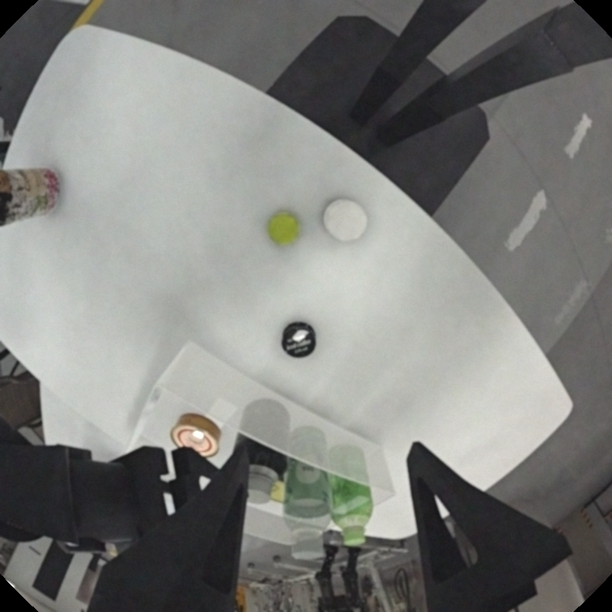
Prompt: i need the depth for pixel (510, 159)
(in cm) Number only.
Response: 85.9

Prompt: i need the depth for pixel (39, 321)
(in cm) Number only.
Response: 31.2

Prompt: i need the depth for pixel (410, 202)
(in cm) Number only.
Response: 25.6

